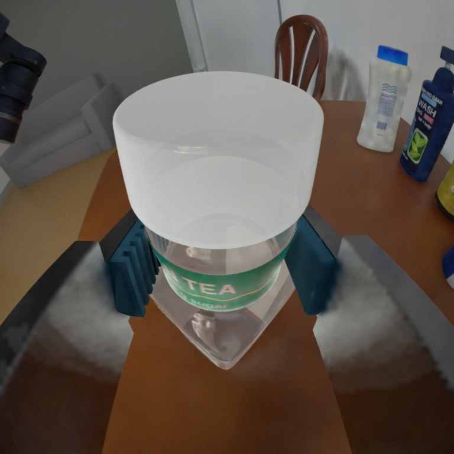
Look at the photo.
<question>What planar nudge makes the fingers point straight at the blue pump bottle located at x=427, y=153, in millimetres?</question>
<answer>339 right / 22 up</answer>
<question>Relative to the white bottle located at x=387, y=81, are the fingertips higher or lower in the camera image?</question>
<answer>lower</answer>
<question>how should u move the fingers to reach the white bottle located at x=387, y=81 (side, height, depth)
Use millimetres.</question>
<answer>278 right / 131 up / 253 forward</answer>
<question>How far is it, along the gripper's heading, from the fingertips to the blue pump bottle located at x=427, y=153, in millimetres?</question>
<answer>197</answer>
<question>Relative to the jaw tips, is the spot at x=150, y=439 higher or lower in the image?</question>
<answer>lower</answer>
